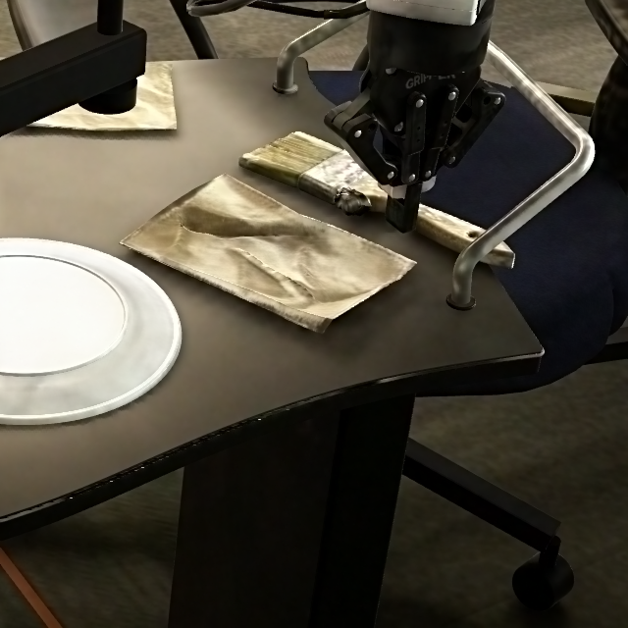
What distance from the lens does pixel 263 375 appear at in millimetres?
1201

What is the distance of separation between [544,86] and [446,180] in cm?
103.7

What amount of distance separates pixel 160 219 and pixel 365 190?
143 mm

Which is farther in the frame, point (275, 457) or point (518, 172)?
point (518, 172)

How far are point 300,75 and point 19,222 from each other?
30.2 cm

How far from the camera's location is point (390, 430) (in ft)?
4.431

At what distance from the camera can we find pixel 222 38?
308.4 centimetres

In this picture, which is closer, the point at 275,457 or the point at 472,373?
the point at 472,373

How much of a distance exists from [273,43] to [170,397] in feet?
6.462

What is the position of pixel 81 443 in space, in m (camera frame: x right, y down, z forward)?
(-0.130, 0.072, 1.130)

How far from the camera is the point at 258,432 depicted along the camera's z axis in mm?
1176

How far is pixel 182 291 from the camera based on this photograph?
1265 mm

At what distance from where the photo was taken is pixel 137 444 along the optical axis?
1134 mm

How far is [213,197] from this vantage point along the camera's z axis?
4.381ft

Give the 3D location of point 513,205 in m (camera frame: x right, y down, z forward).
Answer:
(0.183, -0.099, 1.855)

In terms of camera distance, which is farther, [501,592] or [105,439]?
[501,592]

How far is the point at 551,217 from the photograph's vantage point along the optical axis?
1847 mm
